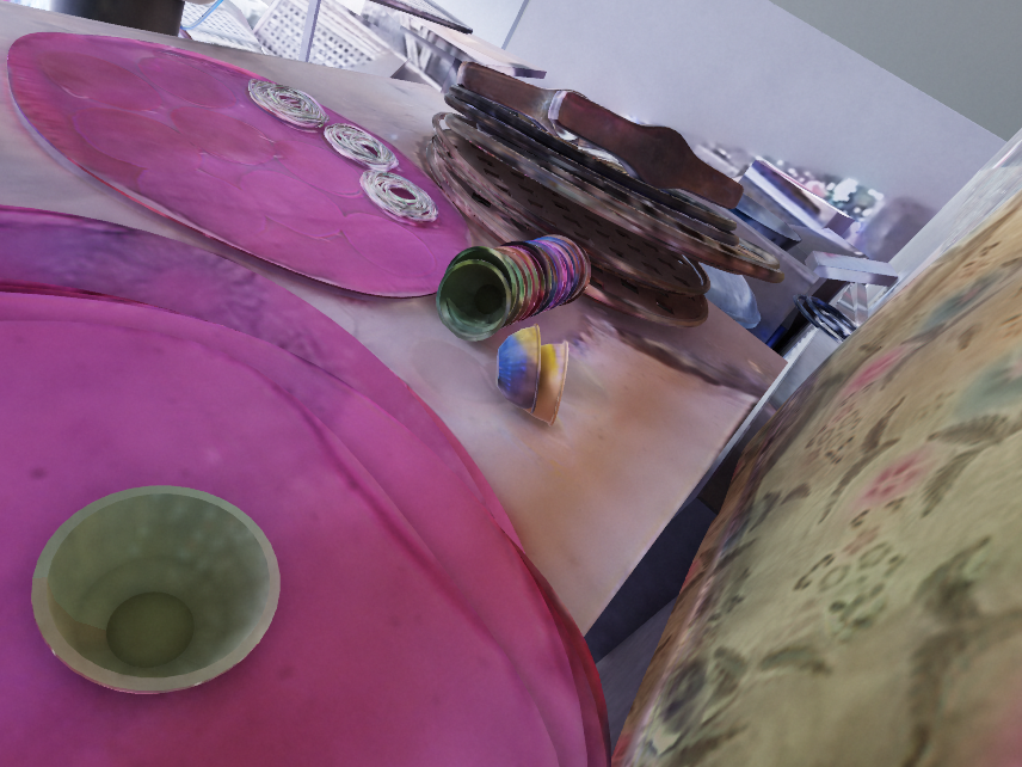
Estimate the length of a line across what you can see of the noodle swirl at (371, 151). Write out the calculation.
Actual size ~ 7.6 cm
Endpoints: (324, 128), (397, 165)
Size in pixels = sqrt((397 - 324)**2 + (165 - 128)**2) = 82 px
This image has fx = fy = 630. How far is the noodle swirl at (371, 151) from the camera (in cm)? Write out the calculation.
Distance from the camera = focal length * actual size / size in pixels = 630 * 7.6 / 82 = 58.4 cm
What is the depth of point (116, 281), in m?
0.32
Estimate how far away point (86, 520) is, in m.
0.17
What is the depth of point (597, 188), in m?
0.57
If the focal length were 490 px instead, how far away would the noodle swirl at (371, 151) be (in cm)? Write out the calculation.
Distance from the camera = focal length * actual size / size in pixels = 490 * 7.6 / 82 = 45.4 cm
